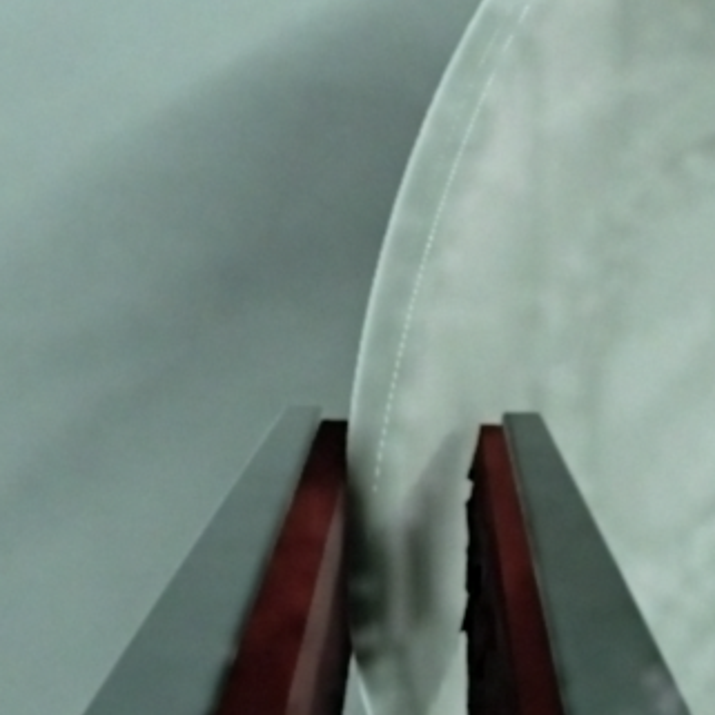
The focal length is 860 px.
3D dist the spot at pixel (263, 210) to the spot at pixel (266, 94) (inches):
0.6
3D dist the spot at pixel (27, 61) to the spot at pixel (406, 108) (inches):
2.2
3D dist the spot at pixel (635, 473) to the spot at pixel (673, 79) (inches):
2.1
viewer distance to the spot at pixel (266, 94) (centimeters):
10.8
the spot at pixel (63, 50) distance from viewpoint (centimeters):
9.0
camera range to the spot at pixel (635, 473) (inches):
4.5
